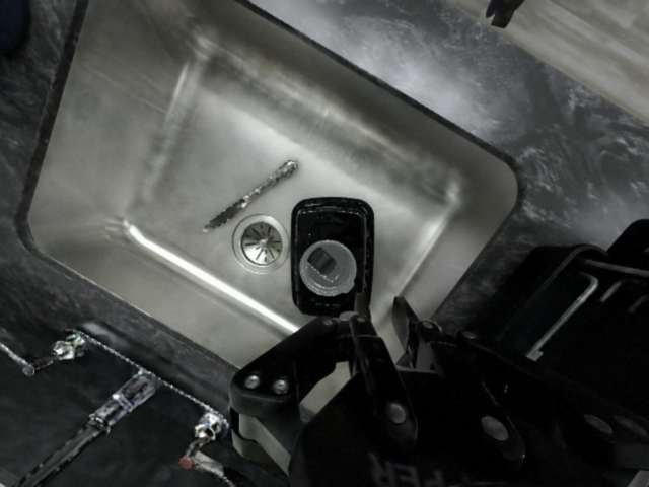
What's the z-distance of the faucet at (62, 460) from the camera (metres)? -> 0.187
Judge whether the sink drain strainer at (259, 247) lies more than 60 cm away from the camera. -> No.
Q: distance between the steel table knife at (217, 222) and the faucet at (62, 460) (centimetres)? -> 31.8
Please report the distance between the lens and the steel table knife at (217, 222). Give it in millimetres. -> 402
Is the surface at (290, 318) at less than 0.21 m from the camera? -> No.
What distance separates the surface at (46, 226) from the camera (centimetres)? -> 30.6
